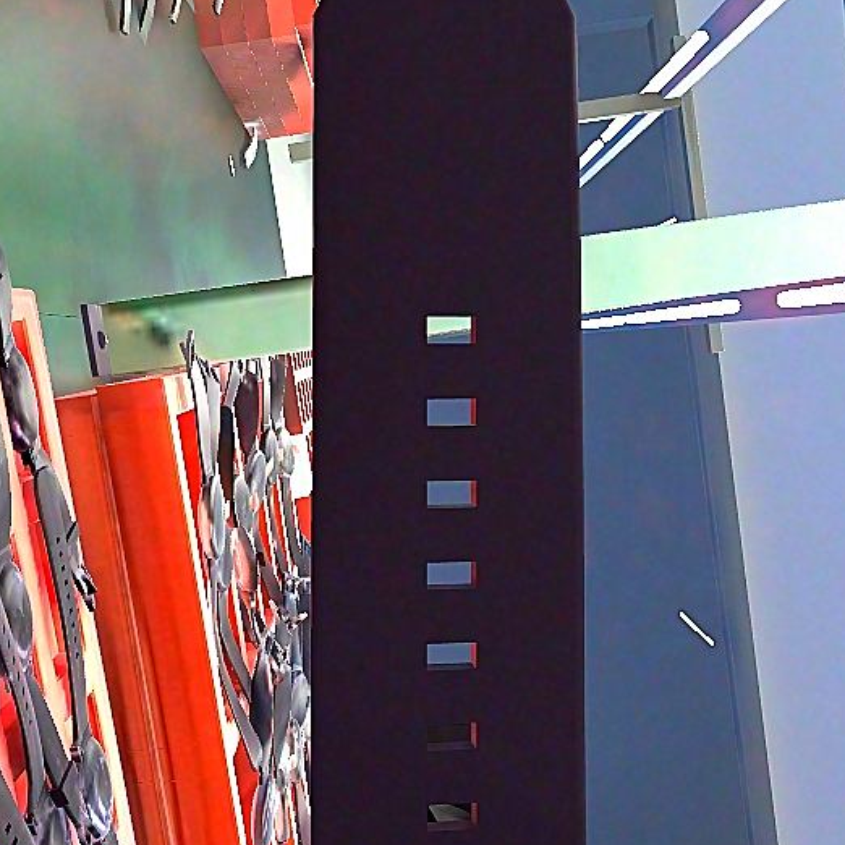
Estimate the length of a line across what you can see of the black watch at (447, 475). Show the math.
Actual span ≈ 2.2 cm
Opposite edges: (310, 475), (584, 475)
Apparent span = 584 - 310 = 274 px
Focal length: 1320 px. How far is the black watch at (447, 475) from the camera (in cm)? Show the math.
Depth = focal length * actual span / apparent span = 1320 * 2.2 / 274 = 10.6 cm
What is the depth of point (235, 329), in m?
0.835
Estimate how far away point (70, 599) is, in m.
0.554
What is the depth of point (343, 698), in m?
0.104
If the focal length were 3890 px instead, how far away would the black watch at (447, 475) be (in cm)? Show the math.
Depth = focal length * actual span / apparent span = 3890 * 2.2 / 274 = 31.2 cm
